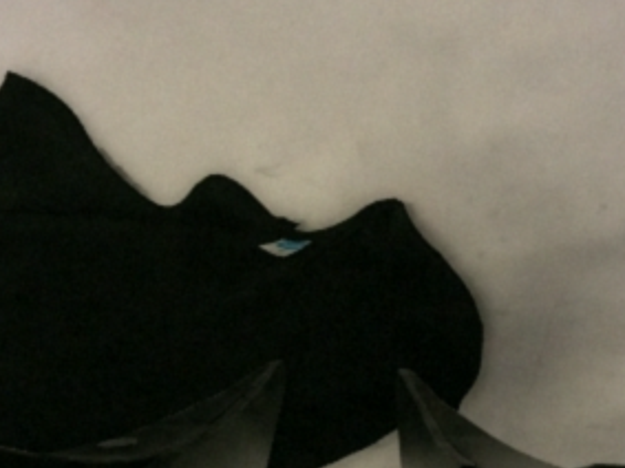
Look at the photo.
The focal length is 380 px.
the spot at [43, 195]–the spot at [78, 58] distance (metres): 0.082
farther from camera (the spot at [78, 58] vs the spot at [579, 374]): spot at [78, 58]
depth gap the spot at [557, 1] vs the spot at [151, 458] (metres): 0.155
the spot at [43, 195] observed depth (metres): 0.261
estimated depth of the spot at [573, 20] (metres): 0.212
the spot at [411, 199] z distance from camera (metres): 0.222
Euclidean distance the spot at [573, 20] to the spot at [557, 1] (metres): 0.014
